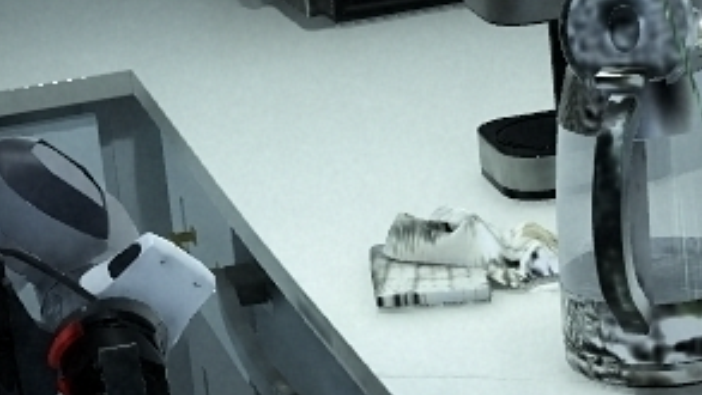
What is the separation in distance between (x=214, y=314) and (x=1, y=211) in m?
1.005

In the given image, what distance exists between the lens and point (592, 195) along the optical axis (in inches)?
78.51

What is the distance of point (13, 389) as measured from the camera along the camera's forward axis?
196.3 cm

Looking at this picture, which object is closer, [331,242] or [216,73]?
[331,242]

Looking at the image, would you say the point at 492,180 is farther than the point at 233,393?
No

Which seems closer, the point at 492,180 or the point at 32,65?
the point at 492,180

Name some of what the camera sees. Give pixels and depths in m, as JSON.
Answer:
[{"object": "crumpled cream towel", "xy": [489, 245], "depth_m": 2.340}]

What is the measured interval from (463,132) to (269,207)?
267mm

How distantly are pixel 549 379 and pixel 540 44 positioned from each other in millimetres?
1018

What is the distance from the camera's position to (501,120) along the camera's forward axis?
2655 mm

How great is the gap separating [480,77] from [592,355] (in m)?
0.915

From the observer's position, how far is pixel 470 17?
10.626 feet

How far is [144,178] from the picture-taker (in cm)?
325.4

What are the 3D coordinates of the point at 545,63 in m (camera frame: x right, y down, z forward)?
(0.213, -0.147, 3.010)

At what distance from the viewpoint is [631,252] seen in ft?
6.731

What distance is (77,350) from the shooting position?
6.382 ft

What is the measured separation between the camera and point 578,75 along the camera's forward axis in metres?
2.055

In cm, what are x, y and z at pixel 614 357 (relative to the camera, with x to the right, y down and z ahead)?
(20.0, 12.2, 208.7)
